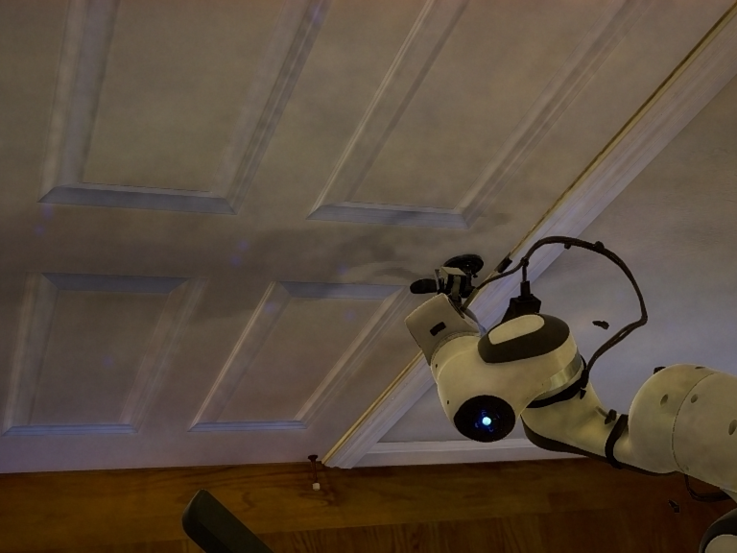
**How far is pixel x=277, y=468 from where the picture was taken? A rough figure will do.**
Depth: 2.3m.

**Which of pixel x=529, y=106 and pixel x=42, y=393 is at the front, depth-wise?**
The nearer one is pixel x=529, y=106.

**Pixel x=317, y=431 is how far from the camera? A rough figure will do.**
Pixel x=317, y=431 sits about 2.1m away.

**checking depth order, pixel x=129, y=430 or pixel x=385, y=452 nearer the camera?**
Pixel x=129, y=430 is in front.

